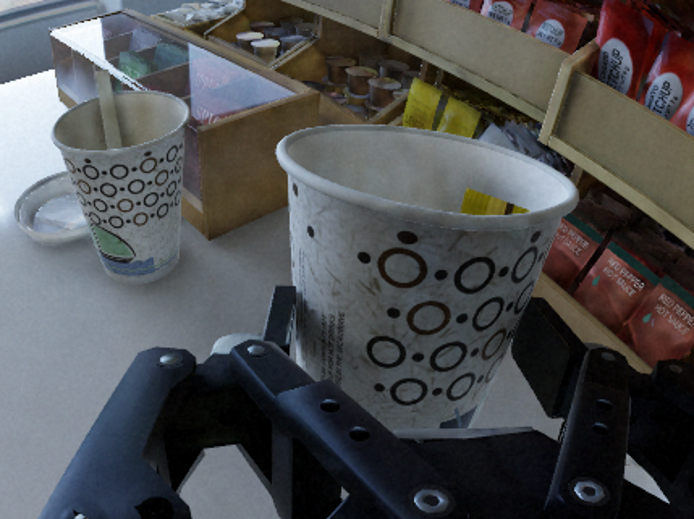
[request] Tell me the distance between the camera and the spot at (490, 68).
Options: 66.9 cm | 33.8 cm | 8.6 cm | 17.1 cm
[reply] 33.8 cm
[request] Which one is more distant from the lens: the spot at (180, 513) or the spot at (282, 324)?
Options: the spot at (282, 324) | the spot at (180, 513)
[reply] the spot at (282, 324)
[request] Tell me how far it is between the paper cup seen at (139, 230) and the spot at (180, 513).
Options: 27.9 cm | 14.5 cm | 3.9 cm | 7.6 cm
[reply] 27.9 cm
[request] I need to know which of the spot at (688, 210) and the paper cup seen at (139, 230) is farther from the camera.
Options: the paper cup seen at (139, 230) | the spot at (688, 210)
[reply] the paper cup seen at (139, 230)
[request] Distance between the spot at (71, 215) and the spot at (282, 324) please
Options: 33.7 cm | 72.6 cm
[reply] 33.7 cm
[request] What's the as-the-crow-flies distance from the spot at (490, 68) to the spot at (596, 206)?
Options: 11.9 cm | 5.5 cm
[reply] 11.9 cm
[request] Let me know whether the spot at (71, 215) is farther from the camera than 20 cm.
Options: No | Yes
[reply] Yes
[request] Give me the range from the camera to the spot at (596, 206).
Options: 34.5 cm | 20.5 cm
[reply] 34.5 cm
